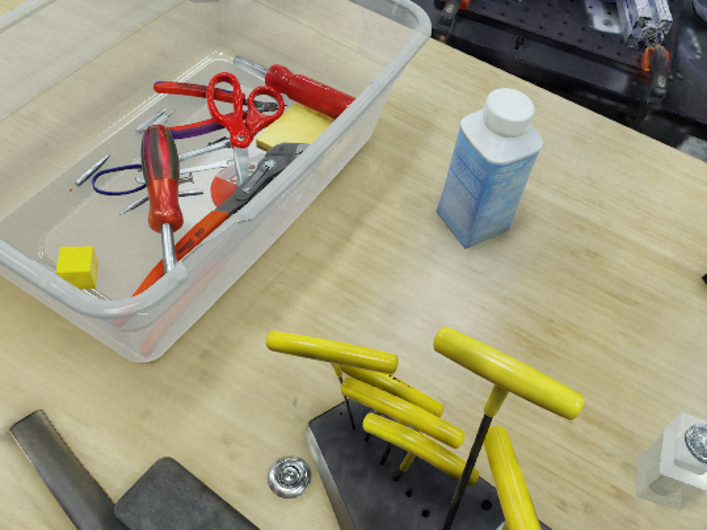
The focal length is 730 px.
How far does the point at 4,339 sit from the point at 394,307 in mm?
305

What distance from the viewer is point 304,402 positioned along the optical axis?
0.568 metres

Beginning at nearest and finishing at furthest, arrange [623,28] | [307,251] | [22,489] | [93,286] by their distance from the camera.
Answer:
[22,489] → [93,286] → [307,251] → [623,28]

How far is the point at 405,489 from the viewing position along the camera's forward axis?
1.658 ft

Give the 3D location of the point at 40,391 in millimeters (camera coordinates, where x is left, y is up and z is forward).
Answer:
(230, -93, 560)

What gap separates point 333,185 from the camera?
0.698 meters

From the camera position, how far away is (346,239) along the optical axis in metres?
0.662

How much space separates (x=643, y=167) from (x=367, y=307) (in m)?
0.349

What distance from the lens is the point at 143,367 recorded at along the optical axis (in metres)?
0.576

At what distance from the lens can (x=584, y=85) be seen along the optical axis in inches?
33.80

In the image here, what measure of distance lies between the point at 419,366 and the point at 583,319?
158mm

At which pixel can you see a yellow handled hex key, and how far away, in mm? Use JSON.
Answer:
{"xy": [340, 353], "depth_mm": 414}

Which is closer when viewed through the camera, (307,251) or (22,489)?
(22,489)

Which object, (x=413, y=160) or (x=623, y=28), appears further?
(x=623, y=28)

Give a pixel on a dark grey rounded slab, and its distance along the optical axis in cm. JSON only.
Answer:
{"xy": [163, 509], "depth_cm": 48.5}

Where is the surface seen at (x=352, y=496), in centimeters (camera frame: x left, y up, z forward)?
(0.0, -15.9, 50.4)

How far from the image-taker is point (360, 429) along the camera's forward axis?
53.9 cm

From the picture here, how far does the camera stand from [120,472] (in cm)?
52.9

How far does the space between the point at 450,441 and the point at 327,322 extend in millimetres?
205
